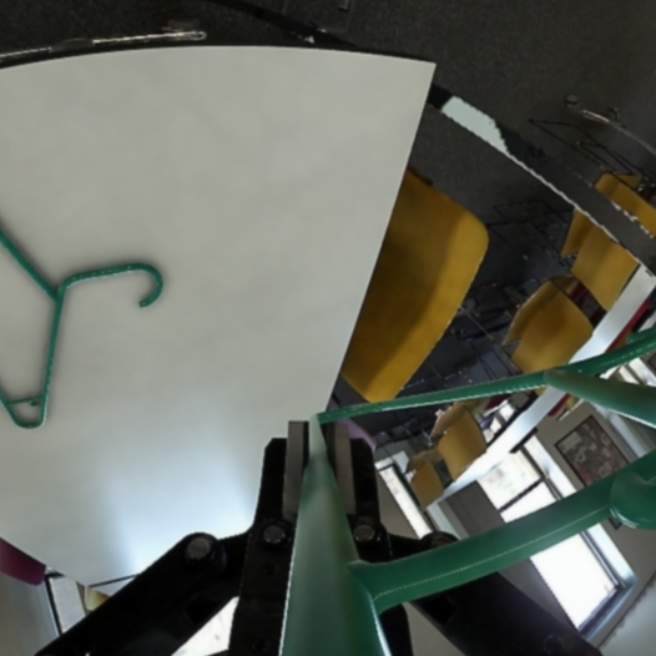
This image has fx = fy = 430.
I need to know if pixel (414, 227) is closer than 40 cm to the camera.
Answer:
Nope.
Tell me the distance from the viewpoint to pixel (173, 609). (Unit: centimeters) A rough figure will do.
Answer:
8 cm.
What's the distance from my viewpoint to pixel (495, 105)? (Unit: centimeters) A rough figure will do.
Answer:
144 cm.
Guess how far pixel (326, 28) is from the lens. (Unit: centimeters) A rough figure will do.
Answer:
95 cm.
